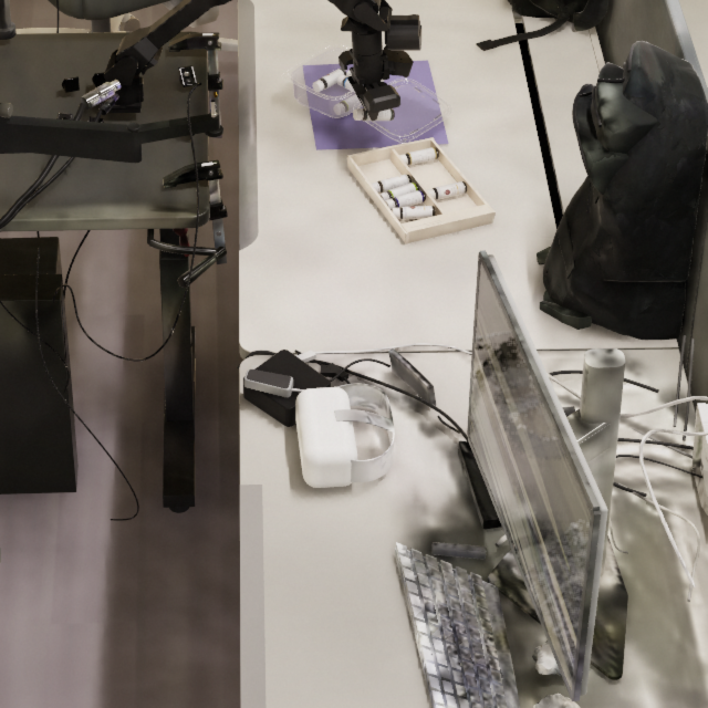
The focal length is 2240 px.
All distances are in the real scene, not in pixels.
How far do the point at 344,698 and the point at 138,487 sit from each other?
1529 millimetres

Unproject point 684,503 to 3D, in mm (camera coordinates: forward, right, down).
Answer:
(3567, 526, 239)

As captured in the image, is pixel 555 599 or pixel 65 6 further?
pixel 65 6

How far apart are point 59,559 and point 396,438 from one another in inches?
42.53

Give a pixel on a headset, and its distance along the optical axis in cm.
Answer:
(337, 446), 354.4 cm

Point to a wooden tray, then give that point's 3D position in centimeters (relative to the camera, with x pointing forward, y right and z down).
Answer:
[430, 174], at (431.3, 14.8, -34.6)

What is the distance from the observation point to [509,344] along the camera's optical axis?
320.9 centimetres

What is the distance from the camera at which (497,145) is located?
14.439 feet

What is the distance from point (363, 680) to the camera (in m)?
3.249

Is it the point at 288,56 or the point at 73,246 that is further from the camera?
the point at 73,246

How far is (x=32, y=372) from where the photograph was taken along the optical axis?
4458 mm

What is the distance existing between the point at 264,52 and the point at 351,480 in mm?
1396

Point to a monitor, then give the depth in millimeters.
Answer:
(563, 576), 3044 millimeters

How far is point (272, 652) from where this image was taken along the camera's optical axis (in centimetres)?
329.3

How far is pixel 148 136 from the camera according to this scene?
3921 mm

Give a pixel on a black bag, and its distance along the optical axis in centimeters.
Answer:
(652, 188), 370.7 centimeters

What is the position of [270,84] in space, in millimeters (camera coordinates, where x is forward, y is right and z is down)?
(4572, -170, -550)

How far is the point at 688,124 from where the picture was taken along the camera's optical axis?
3658 mm

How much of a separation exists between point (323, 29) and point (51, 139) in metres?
0.988

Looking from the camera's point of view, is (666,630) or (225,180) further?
(225,180)

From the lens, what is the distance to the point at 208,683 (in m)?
4.230

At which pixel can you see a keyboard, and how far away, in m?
(483, 674), 3.233 m
